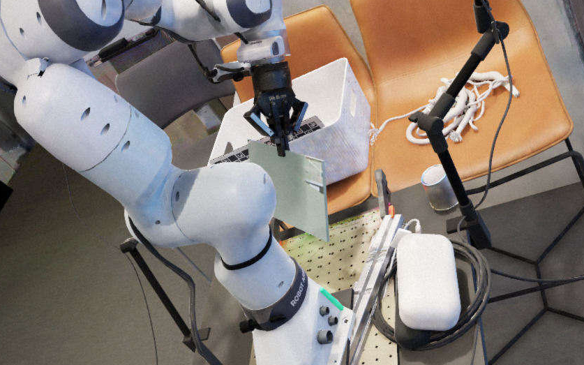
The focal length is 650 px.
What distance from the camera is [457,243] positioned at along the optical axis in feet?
3.748

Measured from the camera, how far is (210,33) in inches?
44.49

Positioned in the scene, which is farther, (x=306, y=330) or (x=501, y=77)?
(x=501, y=77)

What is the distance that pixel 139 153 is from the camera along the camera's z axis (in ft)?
2.699

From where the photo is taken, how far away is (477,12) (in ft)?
3.437

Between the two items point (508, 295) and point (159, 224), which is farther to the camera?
point (508, 295)

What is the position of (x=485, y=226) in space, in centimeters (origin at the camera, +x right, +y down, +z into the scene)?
(36.2, 8.2, 120.6)

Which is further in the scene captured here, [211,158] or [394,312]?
[211,158]

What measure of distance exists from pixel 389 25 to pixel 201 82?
1103mm

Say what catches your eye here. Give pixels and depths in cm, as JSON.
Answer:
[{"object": "white rounded box", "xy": [415, 293], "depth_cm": 100.5}, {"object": "braided white rope", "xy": [456, 136], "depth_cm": 146.2}]

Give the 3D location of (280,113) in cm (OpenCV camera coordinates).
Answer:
(-2.1, -13.0, 122.5)

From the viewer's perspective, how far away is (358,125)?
1.560 metres

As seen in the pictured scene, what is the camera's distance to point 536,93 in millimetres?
1413

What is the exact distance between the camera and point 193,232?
3.031 feet

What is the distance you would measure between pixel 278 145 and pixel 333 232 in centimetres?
23.9

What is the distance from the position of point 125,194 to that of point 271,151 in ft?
1.545

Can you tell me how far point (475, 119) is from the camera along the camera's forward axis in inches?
58.92

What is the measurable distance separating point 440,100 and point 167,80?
173.1 centimetres
